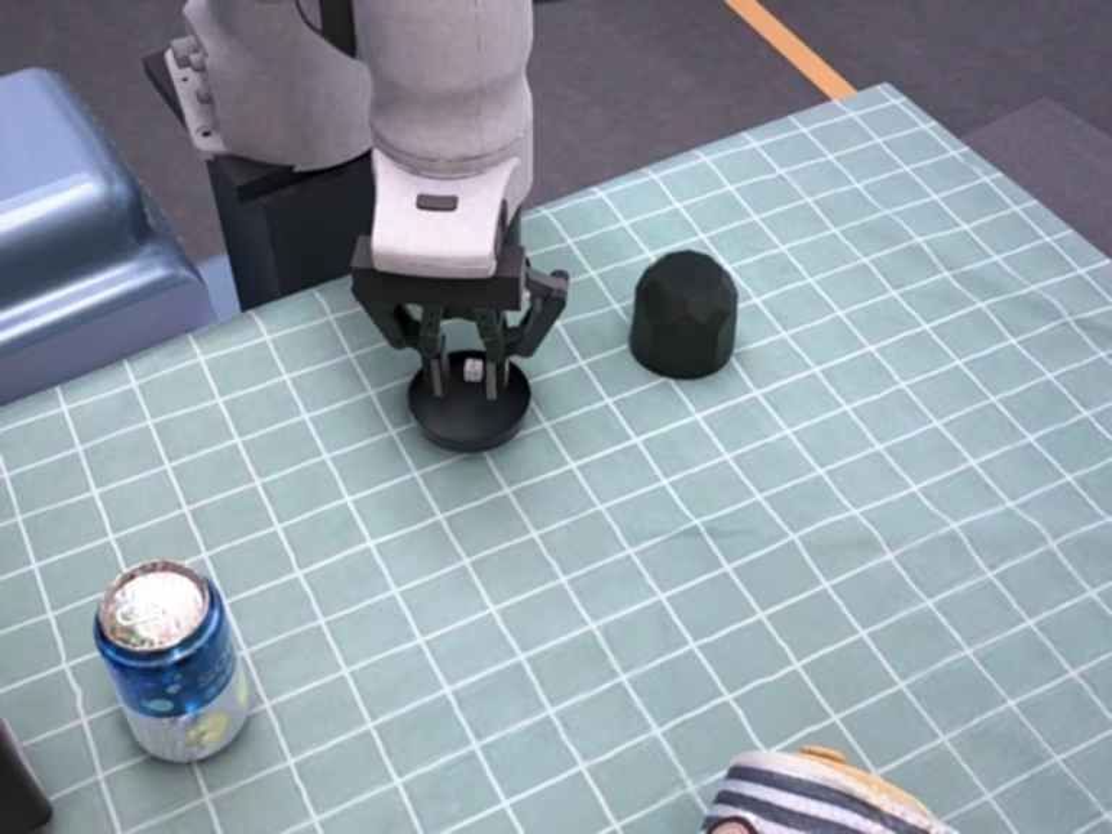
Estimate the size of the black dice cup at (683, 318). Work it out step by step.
Actual size ≈ 8.8 cm
Endpoints: (674, 379), (695, 252)
Apparent size = √((695 - 674)² + (379 - 252)²) = 129 px
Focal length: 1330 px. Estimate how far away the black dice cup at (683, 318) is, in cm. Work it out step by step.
Depth = focal length × actual size / apparent size = 1330 × 8.8 / 129 = 90.7 cm
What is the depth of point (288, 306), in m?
0.958
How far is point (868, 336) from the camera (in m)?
0.952
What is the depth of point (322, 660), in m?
0.771
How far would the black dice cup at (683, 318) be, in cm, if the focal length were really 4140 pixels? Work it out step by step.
Depth = focal length × actual size / apparent size = 4140 × 8.8 / 129 = 282.4 cm
